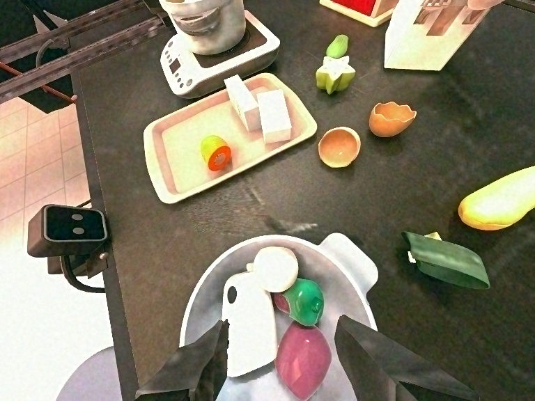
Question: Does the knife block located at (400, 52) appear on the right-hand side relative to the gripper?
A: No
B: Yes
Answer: B

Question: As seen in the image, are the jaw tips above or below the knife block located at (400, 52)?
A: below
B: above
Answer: A

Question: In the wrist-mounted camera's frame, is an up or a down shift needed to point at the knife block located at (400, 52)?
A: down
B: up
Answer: B

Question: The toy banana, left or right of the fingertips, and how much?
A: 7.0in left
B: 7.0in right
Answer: B

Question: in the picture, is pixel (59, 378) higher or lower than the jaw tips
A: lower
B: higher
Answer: A

